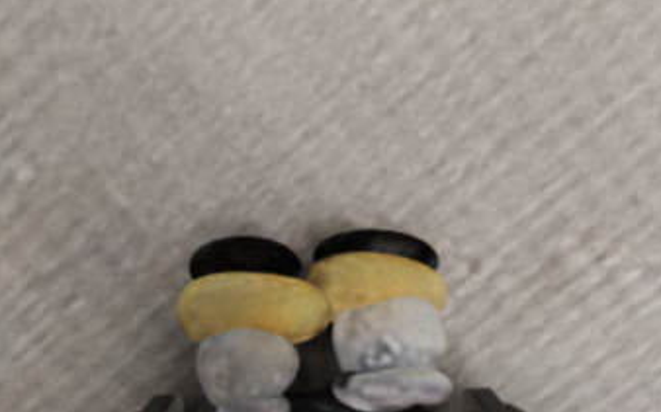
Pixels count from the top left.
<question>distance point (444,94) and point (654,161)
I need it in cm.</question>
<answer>7.0cm.</answer>
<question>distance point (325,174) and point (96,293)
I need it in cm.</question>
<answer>8.3cm.</answer>
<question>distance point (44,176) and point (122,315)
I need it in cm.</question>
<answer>4.9cm.</answer>
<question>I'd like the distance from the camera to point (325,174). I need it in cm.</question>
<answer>16.0cm.</answer>
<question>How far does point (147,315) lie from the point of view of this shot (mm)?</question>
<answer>158mm.</answer>
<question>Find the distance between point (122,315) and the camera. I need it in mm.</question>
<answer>157mm.</answer>
